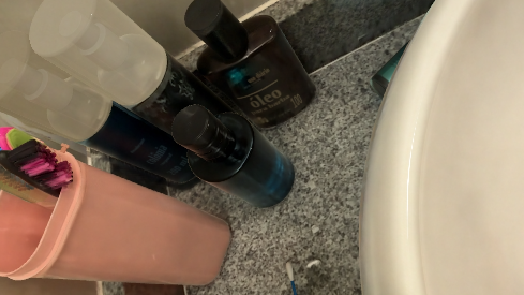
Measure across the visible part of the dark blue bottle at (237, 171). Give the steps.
Actual size ~ 4.8 cm
Endpoints: (222, 190), (265, 137)
Size in pixels = sqrt((265 - 222)**2 + (190 - 137)**2) = 68 px
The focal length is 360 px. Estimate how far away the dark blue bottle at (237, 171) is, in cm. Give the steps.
Distance from the camera = focal length * actual size / size in pixels = 360 * 4.8 / 68 = 25.4 cm
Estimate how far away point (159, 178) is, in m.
0.334
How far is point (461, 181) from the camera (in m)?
0.169
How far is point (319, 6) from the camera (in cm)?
25.9
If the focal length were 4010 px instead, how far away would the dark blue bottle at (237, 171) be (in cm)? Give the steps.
Distance from the camera = focal length * actual size / size in pixels = 4010 * 4.8 / 68 = 283.1 cm
